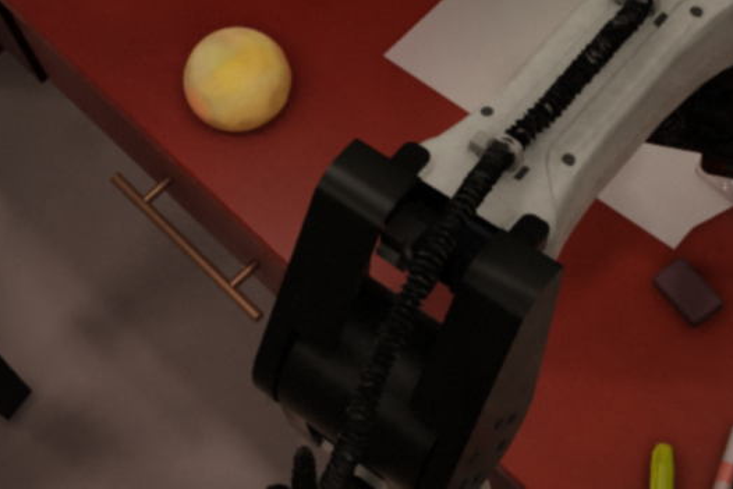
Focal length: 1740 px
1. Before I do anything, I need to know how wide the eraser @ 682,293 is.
2.5 centimeters
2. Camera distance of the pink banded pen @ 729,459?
100.5 centimeters
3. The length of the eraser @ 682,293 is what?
4.0 centimeters
